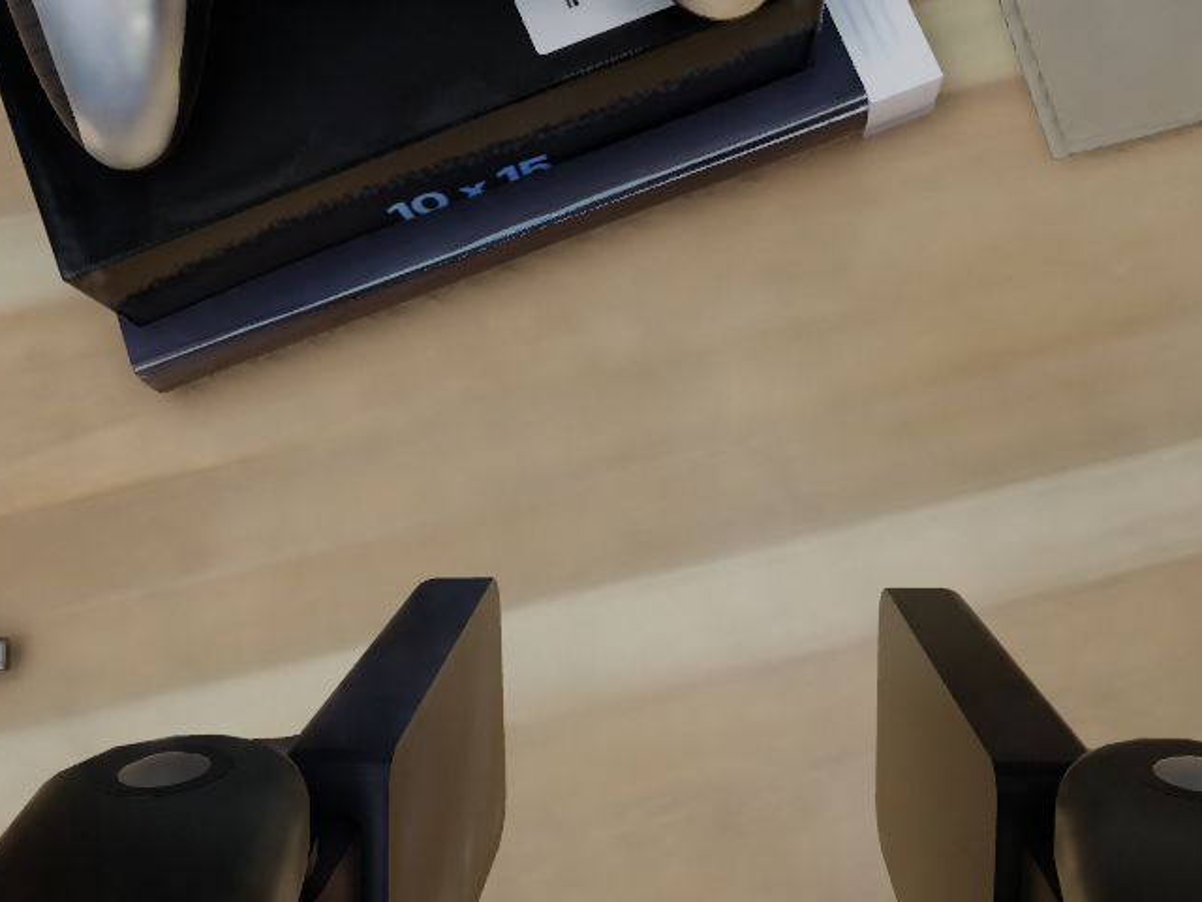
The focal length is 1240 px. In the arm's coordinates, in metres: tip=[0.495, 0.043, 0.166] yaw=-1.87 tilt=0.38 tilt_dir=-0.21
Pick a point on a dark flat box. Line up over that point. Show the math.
Dark flat box: pixel (724, 143)
Where the gripper would land: (723, 731)
Error right in the image ~ 0.001 m
Error up in the image ~ 0.139 m
Image right, in the arm's axes = (cos(yaw), sin(yaw)) = (cos(-1.87), sin(-1.87)) = (-0.295, -0.956)
Image up, in the arm's axes = (-sin(yaw), cos(yaw)) = (0.956, -0.295)
Move = error right * image right + error up * image up = 0.001 * (-0.295, -0.956) + 0.139 * (0.956, -0.295) = (0.133, -0.042) m
Target = tip + move = (0.495, 0.043) + (0.133, -0.042) = (0.628, 0.001) m
Length of the move = sqrt(0.133**2 + (-0.042)**2) = 0.139 m
Already lined up (within 0.02 m)? 0.139 >= 0.02, so no
